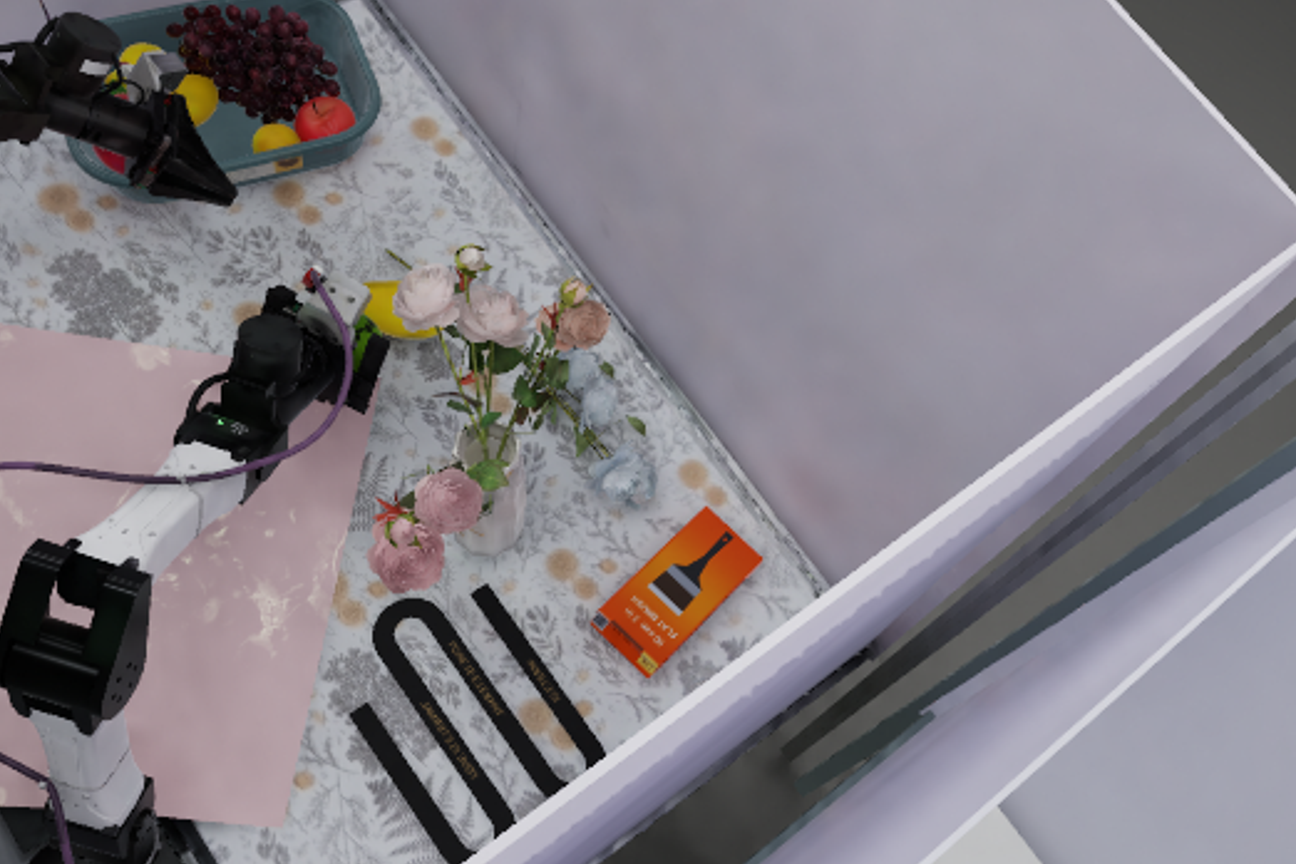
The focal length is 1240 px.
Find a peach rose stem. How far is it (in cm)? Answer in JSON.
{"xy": [577, 316], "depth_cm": 113.1}
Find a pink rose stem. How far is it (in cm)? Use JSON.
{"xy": [413, 562], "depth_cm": 98.6}
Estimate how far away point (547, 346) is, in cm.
116.7
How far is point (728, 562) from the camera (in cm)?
151.2
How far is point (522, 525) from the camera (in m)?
1.479
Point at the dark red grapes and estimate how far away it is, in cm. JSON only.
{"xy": [239, 68], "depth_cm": 157.0}
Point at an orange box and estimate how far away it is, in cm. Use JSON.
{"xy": [688, 582], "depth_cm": 149.0}
